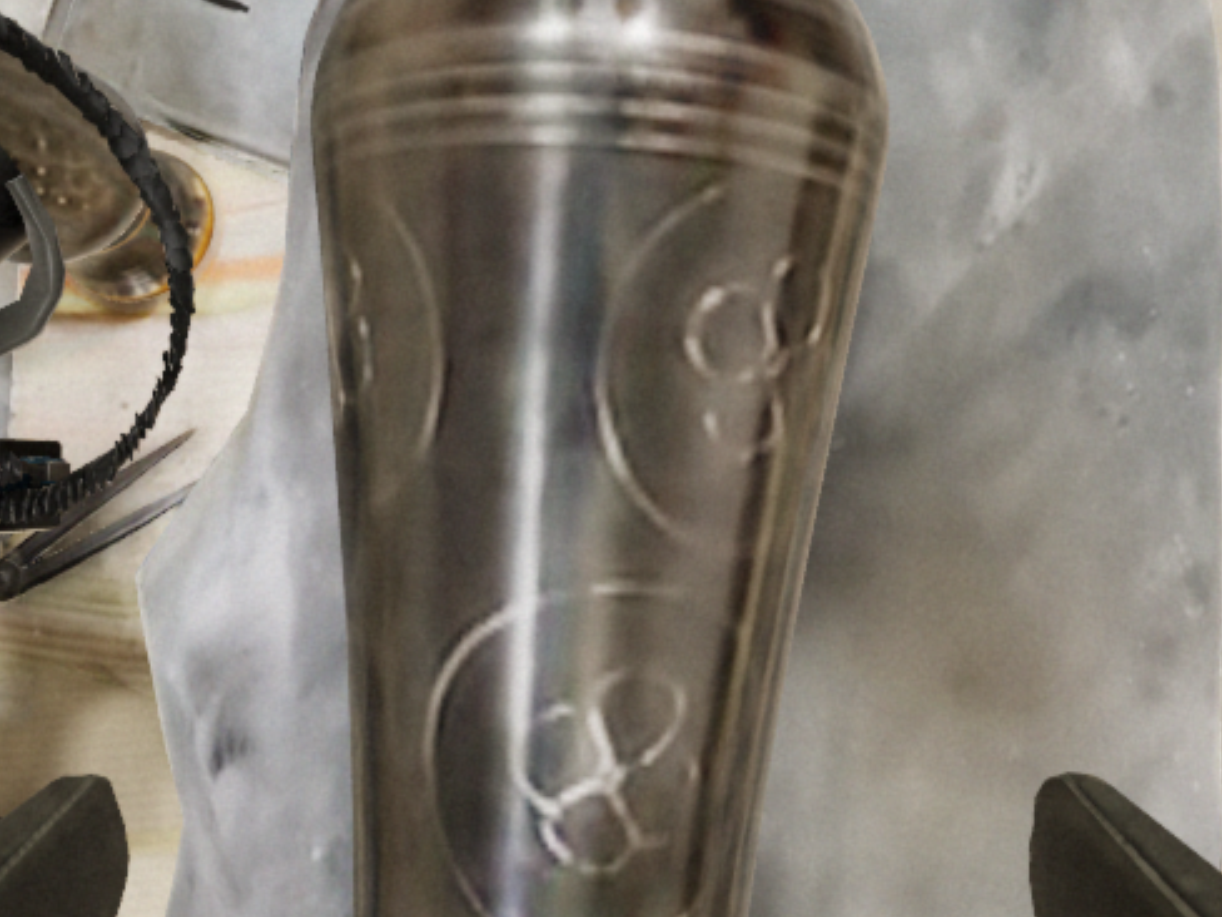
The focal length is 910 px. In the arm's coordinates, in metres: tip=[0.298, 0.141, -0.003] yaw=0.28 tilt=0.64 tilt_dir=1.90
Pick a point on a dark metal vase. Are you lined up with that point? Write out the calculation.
Dark metal vase: pixel (522, 710)
Going straight down, the gripper lands at: (581, 756)
Offset right in the image ≈ -0.008 m
Offset up in the image ≈ 0.005 m
Image right, in the arm's axes = (cos(yaw), sin(yaw)) = (cos(0.28), sin(0.28)) = (0.961, 0.276)
Image up, in the arm's axes = (-sin(yaw), cos(yaw)) = (-0.276, 0.961)
Move = offset right * image right + offset up * image up = -0.008 * (0.961, 0.276) + 0.005 * (-0.276, 0.961) = (-0.009, 0.003) m
New position = tip + move = (0.298, 0.141) + (-0.009, 0.003) = (0.289, 0.144) m
Length of the move = sqrt((-0.009)^2 + 0.003^2) = 0.009 m
Lined up (within 0.02 m)? 0.009 < 0.02, so yes
